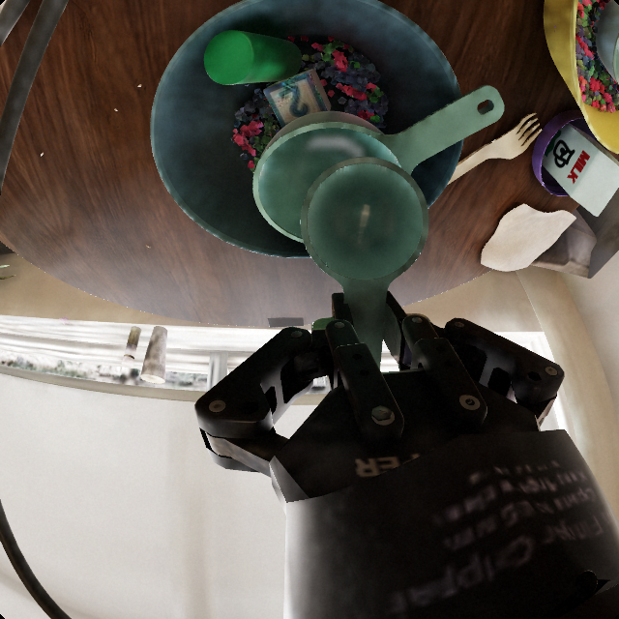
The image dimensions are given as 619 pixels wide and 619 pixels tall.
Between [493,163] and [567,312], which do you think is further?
[567,312]

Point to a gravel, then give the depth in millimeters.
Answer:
(358,91), 161 millimeters

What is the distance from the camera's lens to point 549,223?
0.263m

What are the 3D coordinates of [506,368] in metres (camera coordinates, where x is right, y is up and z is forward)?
(0.078, -0.023, 0.099)

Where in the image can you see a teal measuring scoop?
(351, 216)

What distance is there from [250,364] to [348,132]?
0.511 feet

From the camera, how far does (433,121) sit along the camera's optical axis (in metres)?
0.123

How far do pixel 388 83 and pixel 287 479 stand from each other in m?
0.217

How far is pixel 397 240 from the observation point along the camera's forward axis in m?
0.155

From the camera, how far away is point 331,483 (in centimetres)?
6.0

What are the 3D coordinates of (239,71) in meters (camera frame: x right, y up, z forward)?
(-0.032, 0.109, 0.104)

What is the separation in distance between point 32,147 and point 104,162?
82 mm

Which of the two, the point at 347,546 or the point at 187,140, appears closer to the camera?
the point at 347,546

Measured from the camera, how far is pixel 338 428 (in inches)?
3.00

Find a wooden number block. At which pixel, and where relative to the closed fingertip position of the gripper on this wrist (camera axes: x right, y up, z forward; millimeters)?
(304, 95), offset (-32, 119, -33)

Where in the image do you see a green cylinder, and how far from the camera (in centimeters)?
(260, 64), 10.5 centimeters

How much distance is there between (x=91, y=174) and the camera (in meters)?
0.195

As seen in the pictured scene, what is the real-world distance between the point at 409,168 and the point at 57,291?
3.700 feet

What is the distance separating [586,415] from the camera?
76.2 centimetres

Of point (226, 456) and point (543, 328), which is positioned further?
point (543, 328)

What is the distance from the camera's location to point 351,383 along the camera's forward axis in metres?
0.085
